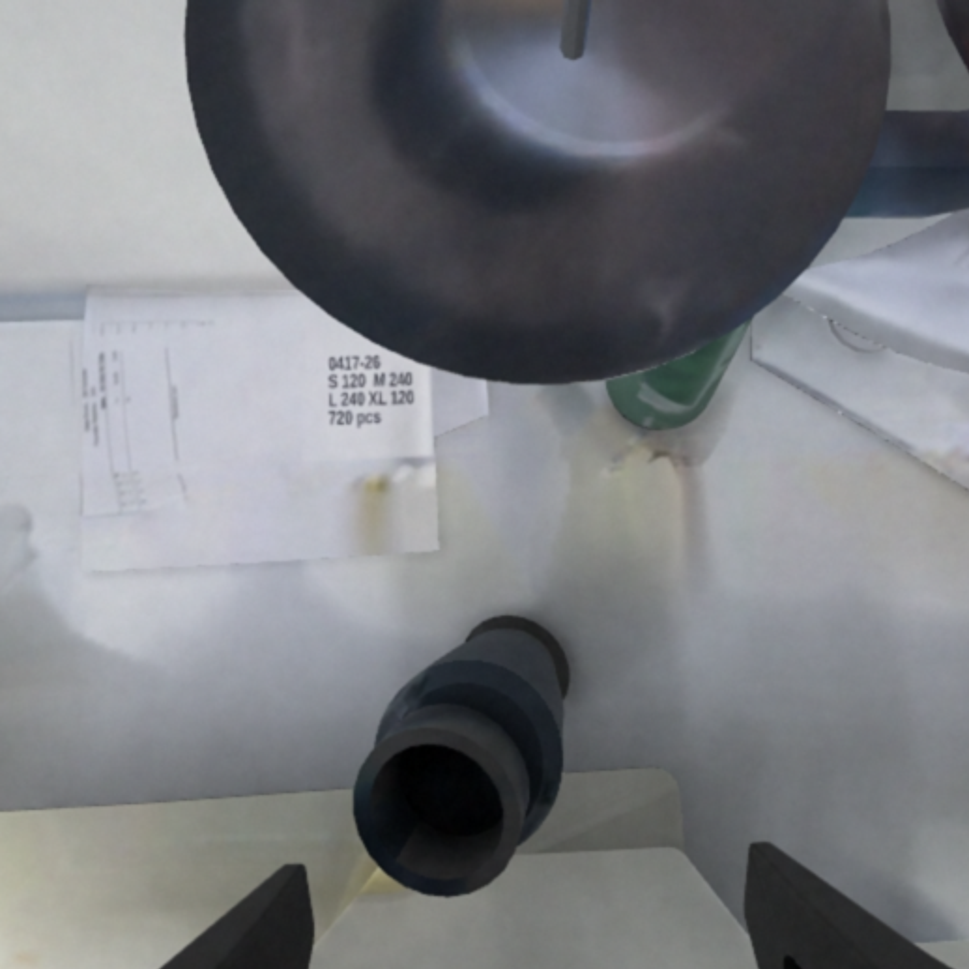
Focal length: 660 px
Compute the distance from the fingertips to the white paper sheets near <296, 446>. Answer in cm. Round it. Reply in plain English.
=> My estimate: 26 centimetres.
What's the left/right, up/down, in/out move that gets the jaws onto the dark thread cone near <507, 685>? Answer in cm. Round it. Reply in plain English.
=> 0 centimetres left, 2 centimetres up and 3 centimetres forward, relative to the hand.
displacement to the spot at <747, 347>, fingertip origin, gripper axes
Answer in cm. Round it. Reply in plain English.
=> 12 centimetres right, 7 centimetres up and 26 centimetres forward in the hand's frame.
